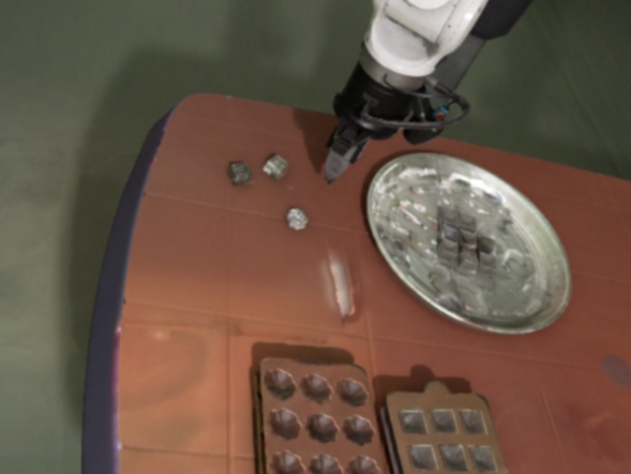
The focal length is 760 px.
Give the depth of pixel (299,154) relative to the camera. 99 cm
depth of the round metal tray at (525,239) 105 cm
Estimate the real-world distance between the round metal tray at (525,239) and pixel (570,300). 10 cm
